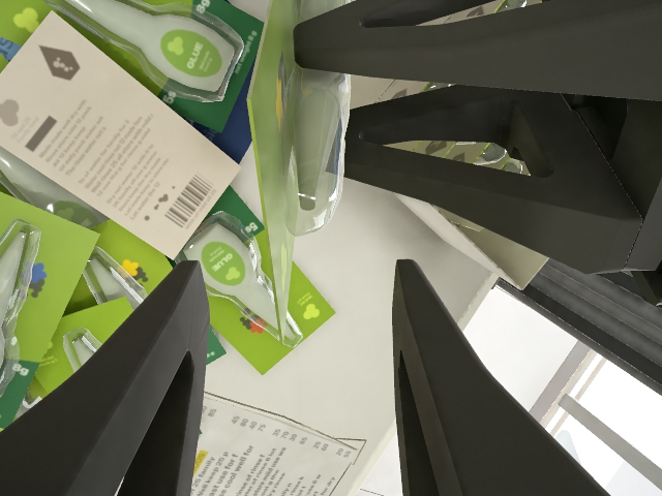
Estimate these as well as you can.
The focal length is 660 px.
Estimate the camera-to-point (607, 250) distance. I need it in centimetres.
approx. 15.0 centimeters
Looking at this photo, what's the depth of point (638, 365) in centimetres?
approx. 67.8 centimeters
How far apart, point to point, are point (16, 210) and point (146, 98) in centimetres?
approx. 7.9 centimeters
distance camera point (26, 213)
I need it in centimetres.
approx. 30.2 centimeters
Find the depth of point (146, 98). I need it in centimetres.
approx. 31.5 centimeters
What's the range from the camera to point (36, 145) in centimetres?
approx. 29.6 centimeters
